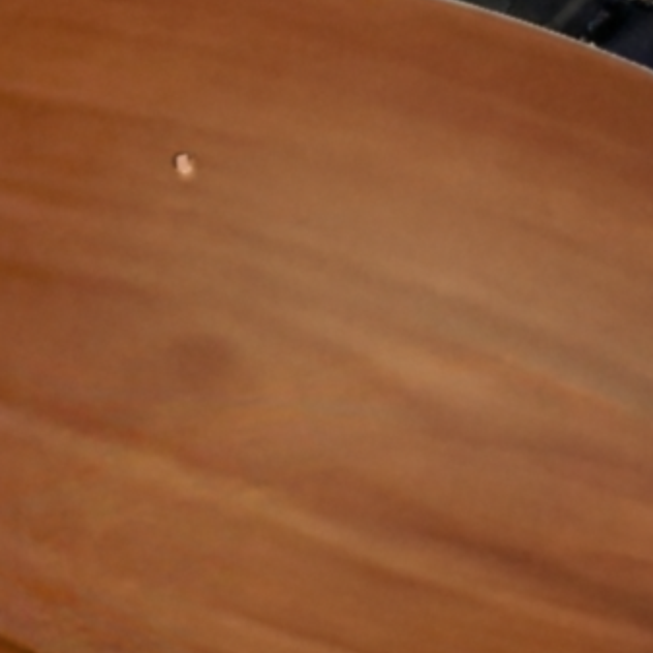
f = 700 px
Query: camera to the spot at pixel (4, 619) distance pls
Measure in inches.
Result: About 5.9in from the camera.
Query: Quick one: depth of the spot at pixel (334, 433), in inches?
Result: It's roughly 6.3in from the lens.
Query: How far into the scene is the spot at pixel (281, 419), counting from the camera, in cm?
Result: I'd estimate 16.0cm.
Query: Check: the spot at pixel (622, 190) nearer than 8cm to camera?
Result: no
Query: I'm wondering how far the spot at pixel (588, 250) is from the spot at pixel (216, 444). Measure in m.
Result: Around 0.102m.
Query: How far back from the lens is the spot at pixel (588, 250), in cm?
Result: I'd estimate 16.8cm.
